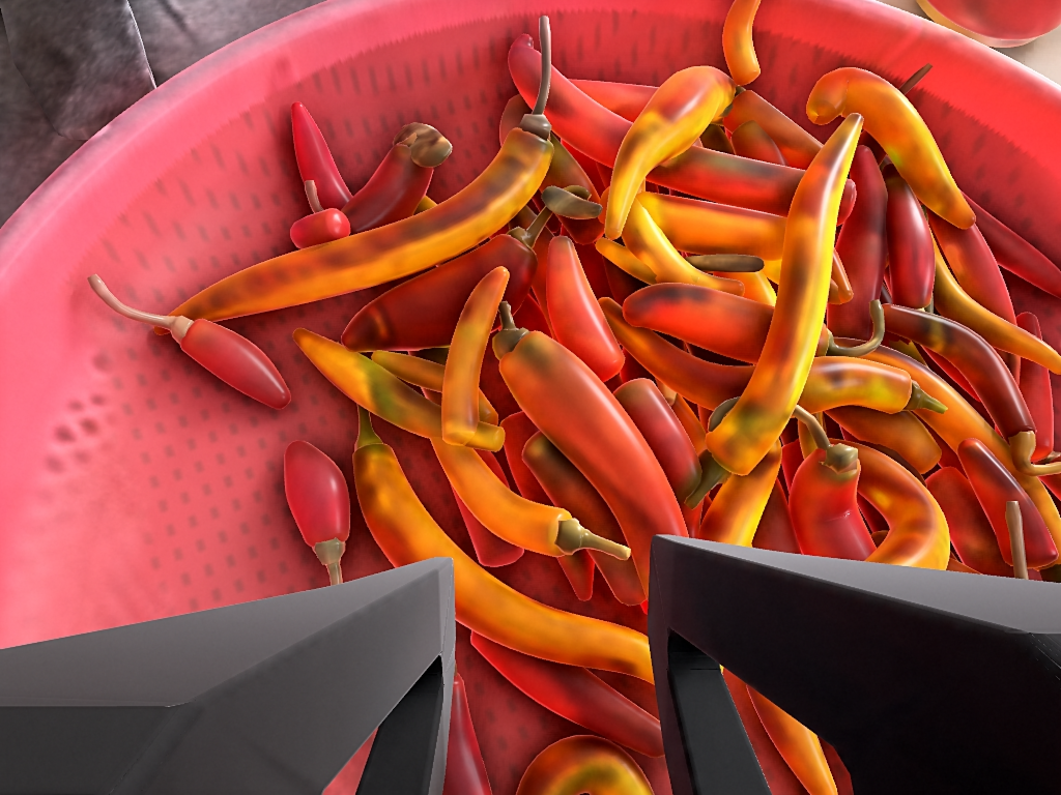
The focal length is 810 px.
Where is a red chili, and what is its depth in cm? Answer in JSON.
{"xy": [306, 469], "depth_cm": 20.2}
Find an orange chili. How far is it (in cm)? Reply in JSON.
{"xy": [506, 624], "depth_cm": 18.5}
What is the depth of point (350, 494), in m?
0.214
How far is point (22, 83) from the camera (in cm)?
24.4
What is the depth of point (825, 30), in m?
0.252
